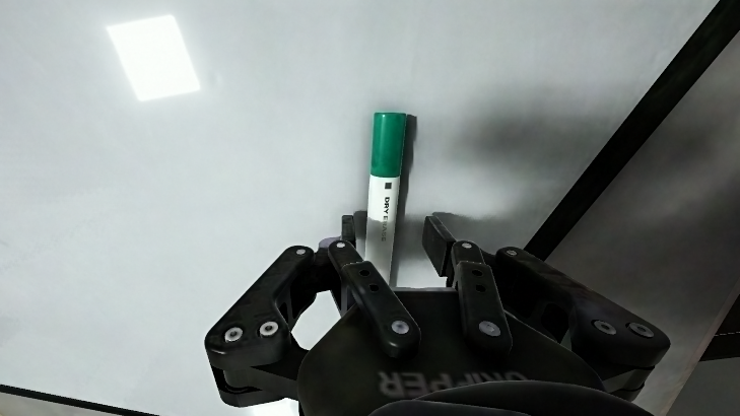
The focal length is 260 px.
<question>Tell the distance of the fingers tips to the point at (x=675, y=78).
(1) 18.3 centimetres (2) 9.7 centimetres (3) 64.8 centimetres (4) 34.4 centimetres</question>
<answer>1</answer>
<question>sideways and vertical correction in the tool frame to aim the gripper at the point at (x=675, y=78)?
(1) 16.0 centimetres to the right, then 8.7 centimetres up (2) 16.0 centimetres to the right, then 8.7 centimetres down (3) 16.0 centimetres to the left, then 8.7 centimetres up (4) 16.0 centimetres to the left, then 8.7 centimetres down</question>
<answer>1</answer>
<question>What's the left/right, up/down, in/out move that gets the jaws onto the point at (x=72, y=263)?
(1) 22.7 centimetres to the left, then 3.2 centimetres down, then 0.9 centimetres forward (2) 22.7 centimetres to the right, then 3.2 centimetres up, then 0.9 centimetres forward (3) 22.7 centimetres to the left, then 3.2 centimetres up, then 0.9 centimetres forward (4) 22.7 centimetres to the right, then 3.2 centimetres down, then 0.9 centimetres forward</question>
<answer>1</answer>
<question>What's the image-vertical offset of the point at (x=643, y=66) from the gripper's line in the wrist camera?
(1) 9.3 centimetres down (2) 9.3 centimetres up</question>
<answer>2</answer>
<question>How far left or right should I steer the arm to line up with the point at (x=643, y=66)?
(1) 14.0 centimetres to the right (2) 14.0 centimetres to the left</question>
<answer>1</answer>
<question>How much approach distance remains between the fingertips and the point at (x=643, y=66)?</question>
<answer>1.0 centimetres</answer>
